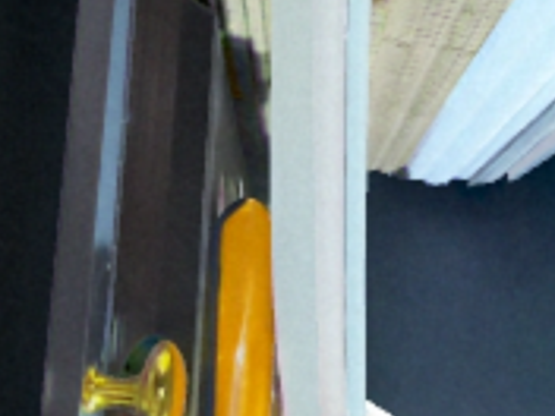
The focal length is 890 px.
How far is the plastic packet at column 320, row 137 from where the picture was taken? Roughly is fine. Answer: That's 0.07 metres.
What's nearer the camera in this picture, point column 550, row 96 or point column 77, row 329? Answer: Point column 77, row 329 is in front.
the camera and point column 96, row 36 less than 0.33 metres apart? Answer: yes
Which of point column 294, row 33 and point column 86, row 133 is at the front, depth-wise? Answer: Point column 294, row 33.
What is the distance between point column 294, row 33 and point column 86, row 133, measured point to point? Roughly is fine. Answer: Roughly 0.16 metres in a straight line.
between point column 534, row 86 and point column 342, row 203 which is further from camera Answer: Point column 534, row 86 is further away.
